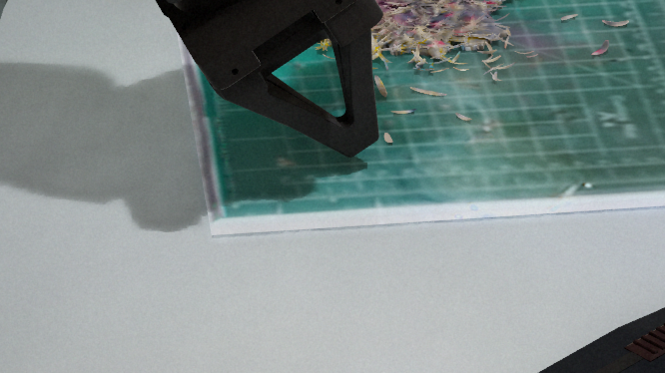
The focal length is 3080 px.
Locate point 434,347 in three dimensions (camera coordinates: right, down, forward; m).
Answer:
(0.037, 0.058, 1.104)

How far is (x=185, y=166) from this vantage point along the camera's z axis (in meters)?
1.217

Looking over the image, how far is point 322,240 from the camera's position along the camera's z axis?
1.168 metres

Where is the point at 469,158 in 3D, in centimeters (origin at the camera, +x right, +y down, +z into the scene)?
(5.4, -1.1, 121.7)

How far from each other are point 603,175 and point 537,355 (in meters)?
0.128

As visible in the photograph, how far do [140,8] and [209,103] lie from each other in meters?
0.095

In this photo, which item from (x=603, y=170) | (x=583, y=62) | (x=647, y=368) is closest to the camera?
(x=647, y=368)

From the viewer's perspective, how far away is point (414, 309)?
3.694ft

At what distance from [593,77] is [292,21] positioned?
0.211 m

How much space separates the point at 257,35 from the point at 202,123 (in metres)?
0.146

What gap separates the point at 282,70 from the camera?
1.280m

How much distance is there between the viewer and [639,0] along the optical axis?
133.5 cm

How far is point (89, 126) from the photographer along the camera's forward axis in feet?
4.083

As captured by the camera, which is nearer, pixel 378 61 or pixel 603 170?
pixel 603 170

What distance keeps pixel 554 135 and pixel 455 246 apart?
9.2 cm

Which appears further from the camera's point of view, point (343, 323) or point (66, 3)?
point (66, 3)

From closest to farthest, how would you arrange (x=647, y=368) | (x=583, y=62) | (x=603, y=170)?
(x=647, y=368)
(x=603, y=170)
(x=583, y=62)

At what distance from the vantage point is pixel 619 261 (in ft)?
3.787

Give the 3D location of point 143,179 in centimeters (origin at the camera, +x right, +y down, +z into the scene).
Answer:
(-7.4, -0.3, 120.8)

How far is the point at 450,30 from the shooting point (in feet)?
4.275

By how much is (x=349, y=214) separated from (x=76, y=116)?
0.137 meters

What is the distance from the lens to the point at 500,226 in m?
1.176
